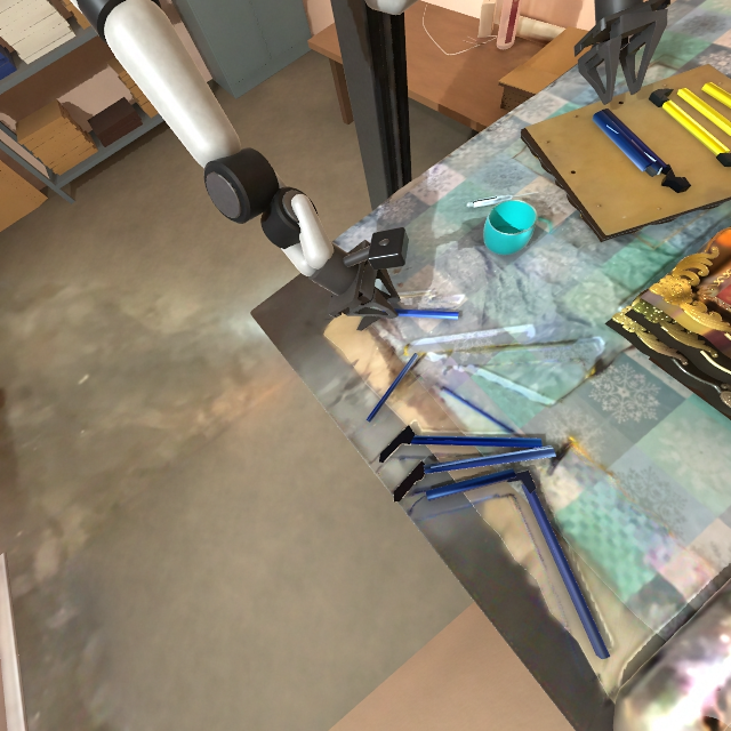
**Question:** Find the depth of the point at [361, 201]. Tell me briefly.
**Answer:** About 1.613 m.

**Question:** Find the depth of the blue bar near [404, 434]. Tell me briefly.
**Answer:** About 0.425 m.

**Question:** Find the depth of the point at [145, 58]. Tell me briefly.
**Answer:** About 0.269 m.

**Question:** Find the depth of the turquoise round container near [500, 237]. Tell me briefly.
**Answer:** About 0.472 m.

